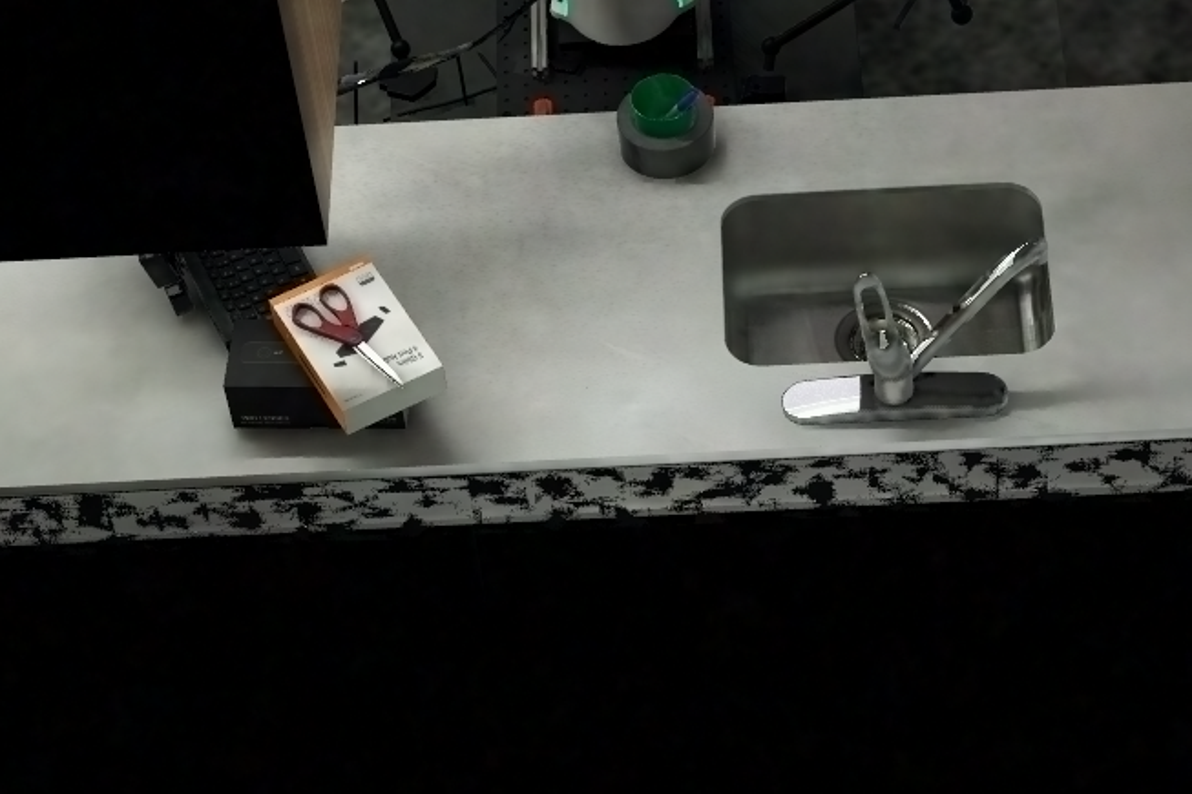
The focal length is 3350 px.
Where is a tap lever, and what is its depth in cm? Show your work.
Position in the image: (880, 358)
Endpoints: (856, 277), (898, 381)
Apparent size = sqrt((898 - 856)**2 + (381 - 277)**2) = 112 px
Actual size ~ 13.1 cm
Distance = focal length * actual size / apparent size = 3350 * 13.1 / 112 = 391.8 cm
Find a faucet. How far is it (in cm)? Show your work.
Position in the image: (835, 397)
Endpoints: (781, 402), (1007, 391)
Apparent size = sqrt((1007 - 781)**2 + (402 - 391)**2) = 226 px
Actual size ~ 25.6 cm
Distance = focal length * actual size / apparent size = 3350 * 25.6 / 226 = 379.5 cm
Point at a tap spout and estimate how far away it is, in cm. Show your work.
Position in the image: (1024, 254)
Endpoints: (879, 399), (1047, 241)
Apparent size = sqrt((1047 - 879)**2 + (399 - 241)**2) = 231 px
Actual size ~ 25.7 cm
Distance = focal length * actual size / apparent size = 3350 * 25.7 / 231 = 372.7 cm
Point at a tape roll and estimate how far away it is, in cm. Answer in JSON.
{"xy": [681, 146], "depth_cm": 399.5}
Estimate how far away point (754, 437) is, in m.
3.784
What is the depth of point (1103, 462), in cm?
365.1
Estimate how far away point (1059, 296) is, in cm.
388.4
